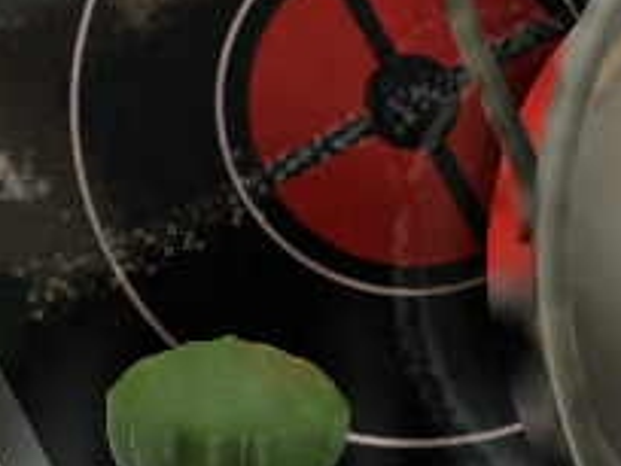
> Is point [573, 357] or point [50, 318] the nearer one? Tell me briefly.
Of point [50, 318] and point [573, 357], the one nearer the lens is point [573, 357].
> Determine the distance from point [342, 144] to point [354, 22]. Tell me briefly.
The Euclidean distance from point [342, 144] to point [354, 22] measures 0.8 inches.
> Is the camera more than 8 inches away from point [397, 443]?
no
